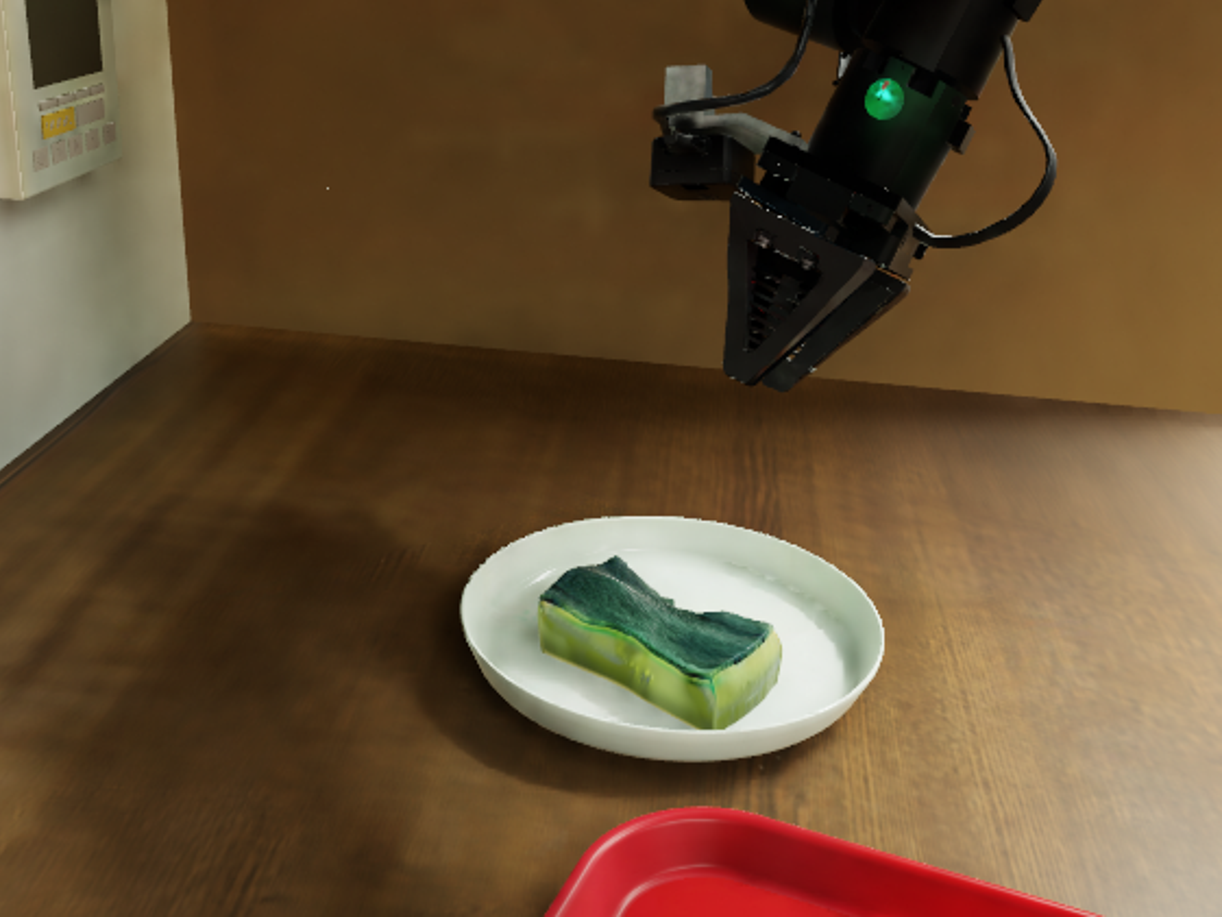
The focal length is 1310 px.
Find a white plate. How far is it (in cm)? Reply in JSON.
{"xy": [678, 560], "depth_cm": 65.5}
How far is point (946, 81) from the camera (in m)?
0.57
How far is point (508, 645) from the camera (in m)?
0.57
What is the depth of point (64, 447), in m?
0.73
